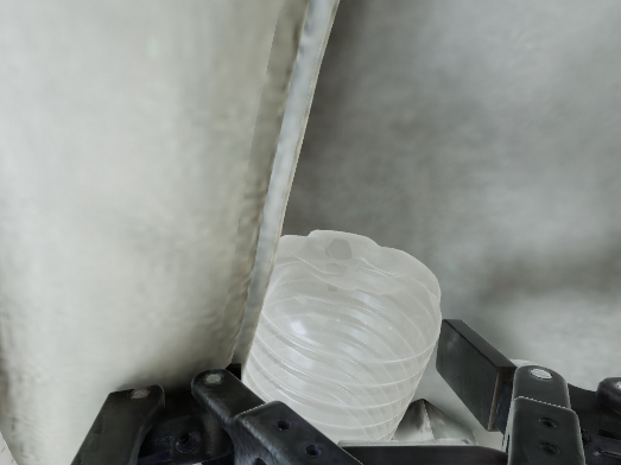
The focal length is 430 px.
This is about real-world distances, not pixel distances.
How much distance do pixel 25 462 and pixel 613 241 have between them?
0.663 feet

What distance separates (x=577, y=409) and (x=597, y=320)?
0.067m

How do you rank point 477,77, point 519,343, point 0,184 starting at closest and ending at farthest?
point 0,184 → point 477,77 → point 519,343

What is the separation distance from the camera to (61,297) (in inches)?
3.16

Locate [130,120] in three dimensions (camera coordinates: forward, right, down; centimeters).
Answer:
(6.9, -3.1, -1.9)

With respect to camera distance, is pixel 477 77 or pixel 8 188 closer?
pixel 8 188

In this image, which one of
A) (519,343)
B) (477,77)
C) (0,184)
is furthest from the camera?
(519,343)

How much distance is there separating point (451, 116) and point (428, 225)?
54 millimetres

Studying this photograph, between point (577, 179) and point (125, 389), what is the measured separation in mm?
148

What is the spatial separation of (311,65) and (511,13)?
6.3 centimetres

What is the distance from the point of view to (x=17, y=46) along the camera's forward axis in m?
0.058

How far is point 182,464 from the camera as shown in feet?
0.337

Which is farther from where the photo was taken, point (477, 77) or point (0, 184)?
point (477, 77)

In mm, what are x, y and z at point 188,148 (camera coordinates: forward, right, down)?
(75, -23, -15)

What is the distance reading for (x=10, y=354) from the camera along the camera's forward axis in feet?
0.284

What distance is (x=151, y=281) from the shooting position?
86 millimetres

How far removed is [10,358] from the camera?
0.286 ft

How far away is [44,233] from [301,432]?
63 mm

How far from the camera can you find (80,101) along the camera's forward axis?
0.064 meters

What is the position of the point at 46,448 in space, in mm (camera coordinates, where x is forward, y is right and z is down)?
(108, -77, 63)

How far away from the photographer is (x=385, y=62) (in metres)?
0.128

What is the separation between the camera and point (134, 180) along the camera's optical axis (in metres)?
0.074
